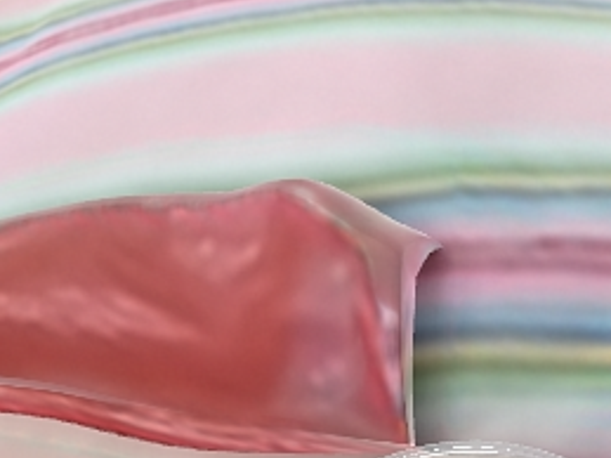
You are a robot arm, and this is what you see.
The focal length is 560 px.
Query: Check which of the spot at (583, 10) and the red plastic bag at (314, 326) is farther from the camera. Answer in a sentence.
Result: Between the spot at (583, 10) and the red plastic bag at (314, 326), the one lying at greater depth is the spot at (583, 10).
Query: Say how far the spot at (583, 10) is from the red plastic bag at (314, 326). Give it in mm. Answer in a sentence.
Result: Taking depth into account, the spot at (583, 10) and the red plastic bag at (314, 326) are 193 mm apart.
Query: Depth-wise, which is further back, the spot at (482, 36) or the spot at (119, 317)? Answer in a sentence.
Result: Between the spot at (482, 36) and the spot at (119, 317), the one lying at greater depth is the spot at (482, 36).
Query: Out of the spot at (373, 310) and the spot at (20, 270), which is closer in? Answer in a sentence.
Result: Of the spot at (373, 310) and the spot at (20, 270), the camera is closer to the spot at (373, 310).
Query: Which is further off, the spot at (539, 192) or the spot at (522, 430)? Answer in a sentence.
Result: Comparing how far the spot at (539, 192) and the spot at (522, 430) are from the camera, the farther is the spot at (539, 192).
